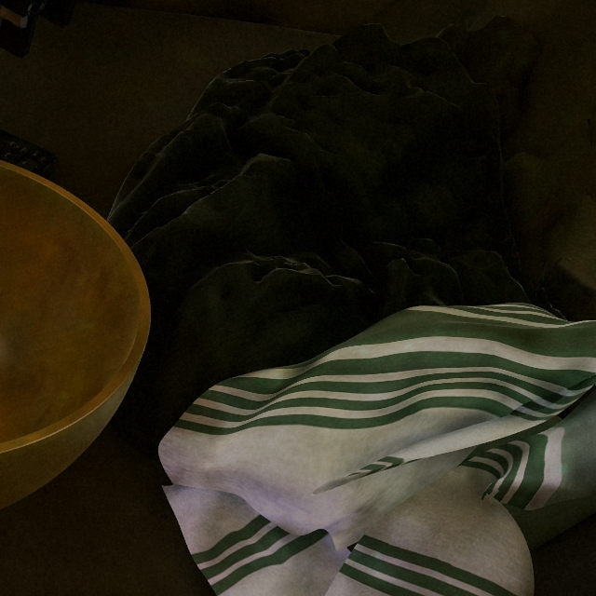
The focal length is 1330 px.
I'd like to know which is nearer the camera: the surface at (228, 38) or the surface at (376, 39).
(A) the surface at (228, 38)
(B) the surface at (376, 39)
(B) the surface at (376, 39)
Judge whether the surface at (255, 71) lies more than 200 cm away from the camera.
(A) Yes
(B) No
(B) No
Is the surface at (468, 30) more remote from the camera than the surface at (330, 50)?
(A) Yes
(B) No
(A) Yes
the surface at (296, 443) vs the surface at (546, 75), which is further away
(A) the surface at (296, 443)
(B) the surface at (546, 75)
(B) the surface at (546, 75)
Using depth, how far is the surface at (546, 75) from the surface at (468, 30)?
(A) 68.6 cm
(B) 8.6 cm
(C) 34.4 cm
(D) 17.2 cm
(D) 17.2 cm
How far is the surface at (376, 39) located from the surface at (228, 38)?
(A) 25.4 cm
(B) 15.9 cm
(A) 25.4 cm
